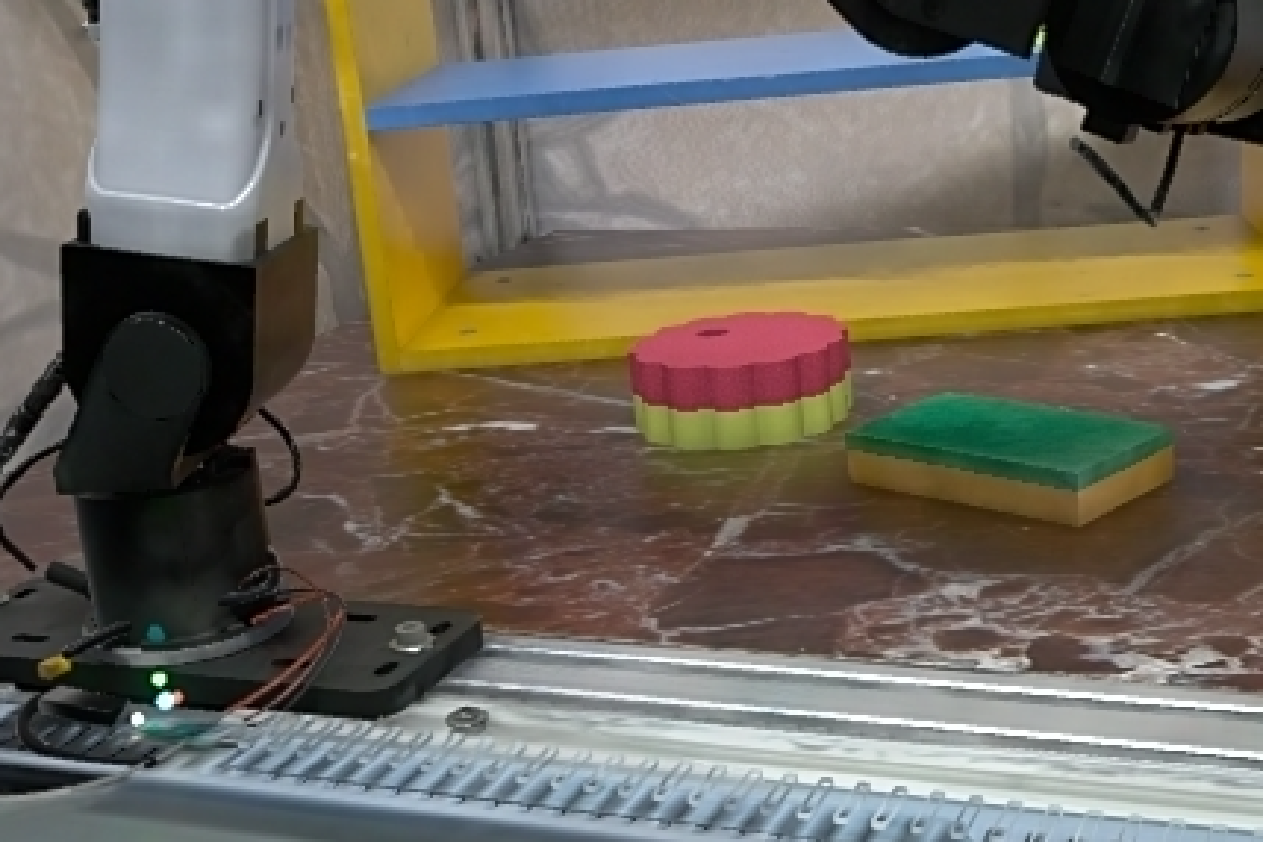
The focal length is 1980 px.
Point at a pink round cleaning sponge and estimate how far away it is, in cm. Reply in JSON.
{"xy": [752, 363], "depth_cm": 87.9}
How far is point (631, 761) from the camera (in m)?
0.59
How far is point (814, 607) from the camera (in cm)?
70.0
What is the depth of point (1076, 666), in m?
0.63
